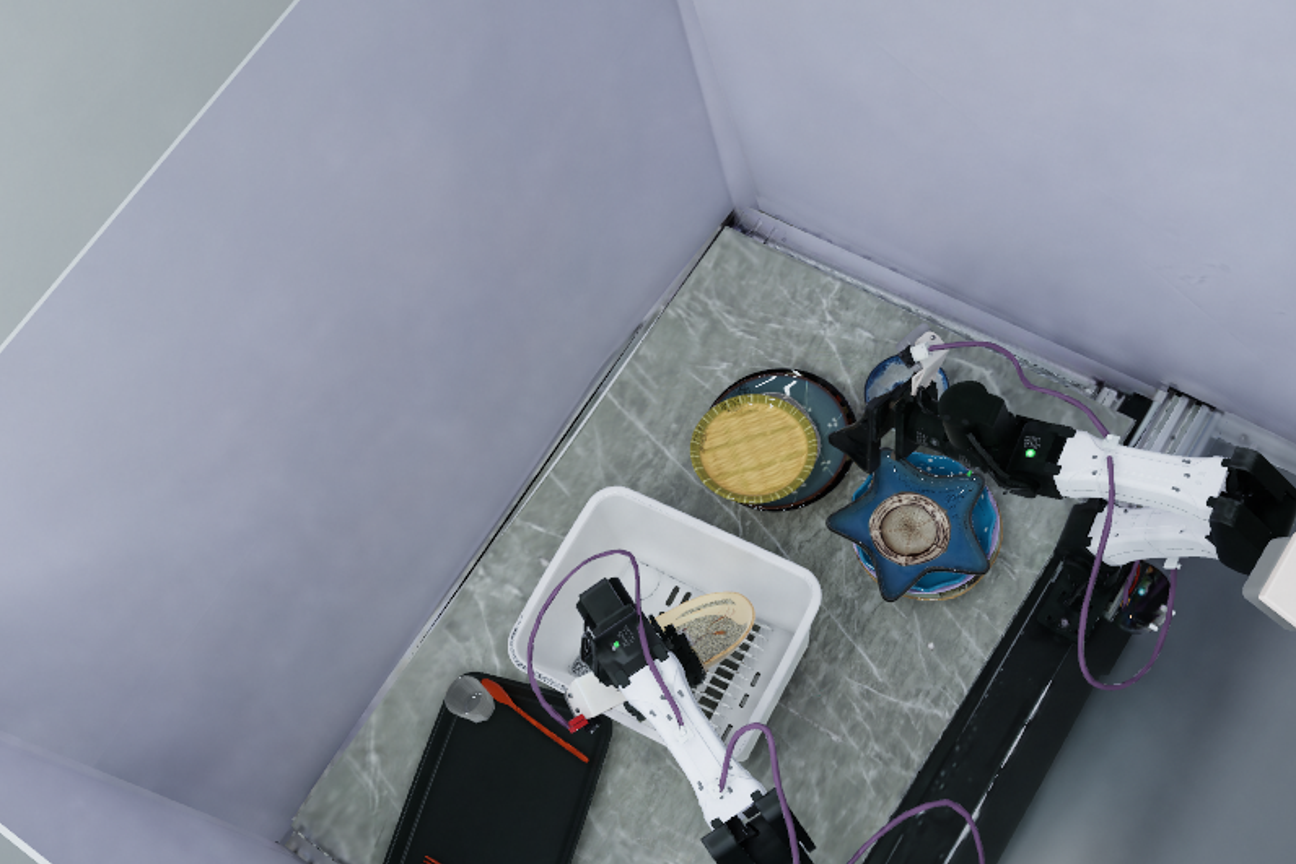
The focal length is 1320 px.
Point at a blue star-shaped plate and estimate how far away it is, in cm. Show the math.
Pixel: (901, 508)
Opposite edges: (843, 538), (979, 497)
Size in pixels = √((979 − 843)² + (538 − 497)²) = 142 px
True size ≈ 19.2 cm
Depth = focal length × true size / size in pixels = 1320 × 19.2 / 142 = 178.5 cm
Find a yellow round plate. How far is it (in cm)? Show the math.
Pixel: (766, 462)
Opposite edges: (690, 449), (816, 449)
Size in pixels = 816 − 690 = 126 px
True size ≈ 17.9 cm
Depth = focal length × true size / size in pixels = 1320 × 17.9 / 126 = 187.5 cm
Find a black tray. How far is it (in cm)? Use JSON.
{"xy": [484, 788], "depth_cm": 182.6}
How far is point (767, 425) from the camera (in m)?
1.890
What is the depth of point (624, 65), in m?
1.675
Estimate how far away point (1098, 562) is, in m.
1.446
